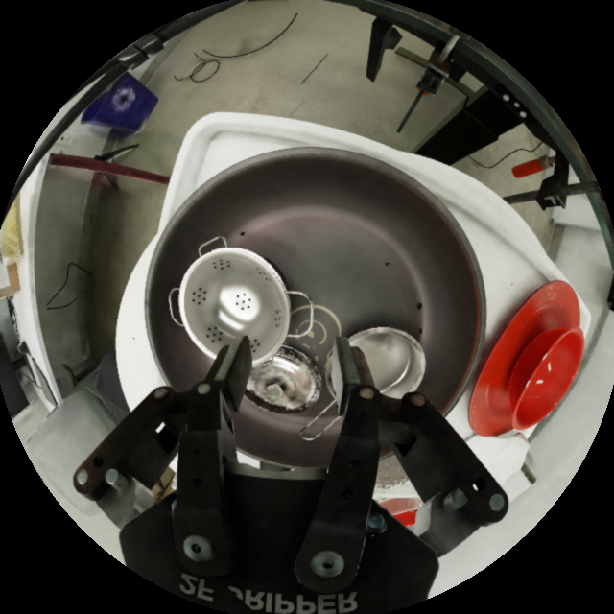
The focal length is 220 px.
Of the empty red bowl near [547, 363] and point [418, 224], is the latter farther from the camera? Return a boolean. False
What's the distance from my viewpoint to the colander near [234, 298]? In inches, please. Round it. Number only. 8
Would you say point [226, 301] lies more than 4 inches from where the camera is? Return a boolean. True
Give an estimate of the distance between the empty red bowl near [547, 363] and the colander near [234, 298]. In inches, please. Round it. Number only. 18
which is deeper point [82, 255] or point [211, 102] point [82, 255]
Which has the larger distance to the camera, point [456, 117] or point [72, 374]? point [72, 374]
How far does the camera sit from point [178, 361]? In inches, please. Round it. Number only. 8
